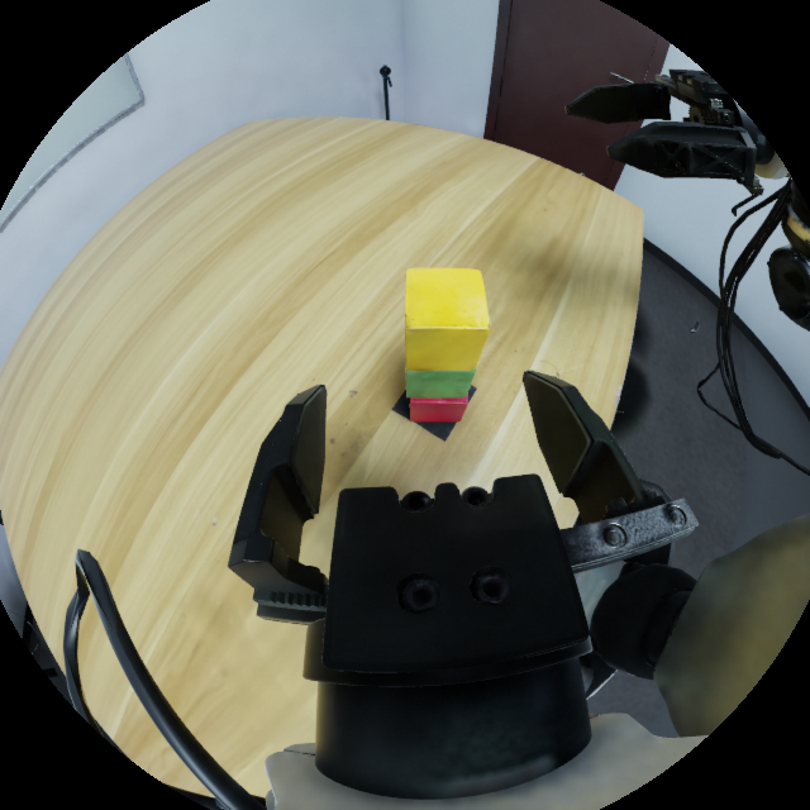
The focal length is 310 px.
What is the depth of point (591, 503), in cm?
8.2
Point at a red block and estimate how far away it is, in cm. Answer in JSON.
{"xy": [444, 405], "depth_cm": 20.6}
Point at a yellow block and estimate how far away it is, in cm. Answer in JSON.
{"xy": [452, 310], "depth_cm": 13.2}
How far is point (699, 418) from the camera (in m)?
1.022
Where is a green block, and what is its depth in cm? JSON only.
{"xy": [456, 384], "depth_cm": 18.2}
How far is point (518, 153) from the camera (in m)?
0.440
